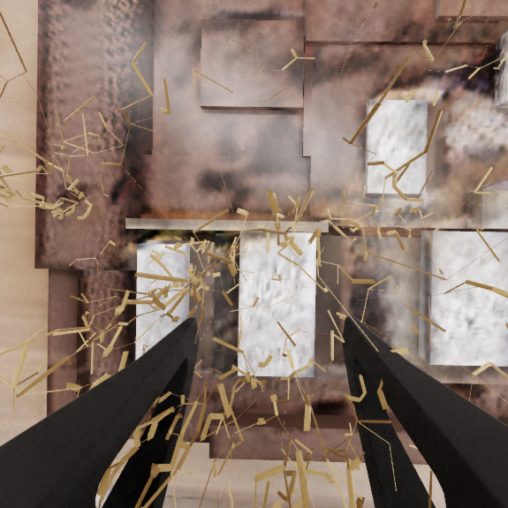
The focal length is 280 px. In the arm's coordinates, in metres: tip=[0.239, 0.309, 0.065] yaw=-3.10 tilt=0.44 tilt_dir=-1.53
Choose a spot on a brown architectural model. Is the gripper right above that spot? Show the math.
Brown architectural model: at (254, 130)
Spot straight below the gripper: (270, 300)
Gap right in the image ≈ -0.011 m
Gap up in the image ≈ 0.098 m
Image right, in the arm's axes = (cos(yaw), sin(yaw)) = (cos(-3.10), sin(-3.10)) = (-0.999, -0.042)
Image up, in the arm's axes = (-sin(yaw), cos(yaw)) = (0.042, -0.999)
Move = gap right × image right + gap up × image up = -0.011 × (-0.999, -0.042) + 0.098 × (0.042, -0.999) = (0.015, -0.097) m
Goal = tip + move = (0.239, 0.309) + (0.015, -0.097) = (0.254, 0.212) m
Distance to move = √(0.015² + (-0.097)²) = 0.098 m
Lined up (within 0.02 m)? 0.098 ≥ 0.02, so no
